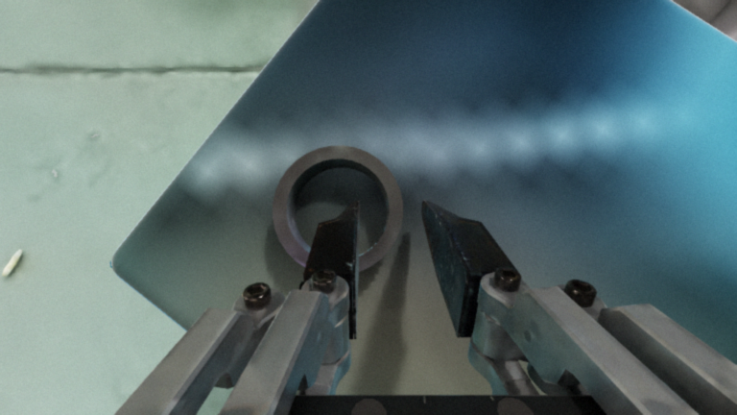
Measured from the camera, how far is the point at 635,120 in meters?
0.147

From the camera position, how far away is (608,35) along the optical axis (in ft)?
0.498

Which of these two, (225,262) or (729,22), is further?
(729,22)

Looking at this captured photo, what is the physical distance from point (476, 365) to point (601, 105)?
141 mm

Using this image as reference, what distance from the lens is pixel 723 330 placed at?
137mm

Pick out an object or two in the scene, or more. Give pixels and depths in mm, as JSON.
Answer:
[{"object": "metal ring", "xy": [302, 171], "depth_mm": 128}]

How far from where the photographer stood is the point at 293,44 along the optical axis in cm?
15.2

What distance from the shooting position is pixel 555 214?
143mm

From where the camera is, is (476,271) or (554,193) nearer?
(476,271)

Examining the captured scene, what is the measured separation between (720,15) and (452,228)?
1.955 feet

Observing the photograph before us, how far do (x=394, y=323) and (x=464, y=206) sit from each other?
0.061 metres

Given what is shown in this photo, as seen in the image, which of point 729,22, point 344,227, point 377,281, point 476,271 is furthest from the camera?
point 729,22

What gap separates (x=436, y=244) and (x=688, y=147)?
13.8 centimetres

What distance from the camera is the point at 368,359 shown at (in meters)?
0.136

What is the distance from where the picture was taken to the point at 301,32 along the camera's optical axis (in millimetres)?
153

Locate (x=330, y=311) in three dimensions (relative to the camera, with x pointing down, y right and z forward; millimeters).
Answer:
(20, -7, 60)

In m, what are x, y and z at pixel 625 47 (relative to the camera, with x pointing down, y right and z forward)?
(-0.077, 0.123, 0.151)

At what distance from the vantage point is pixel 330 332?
61mm
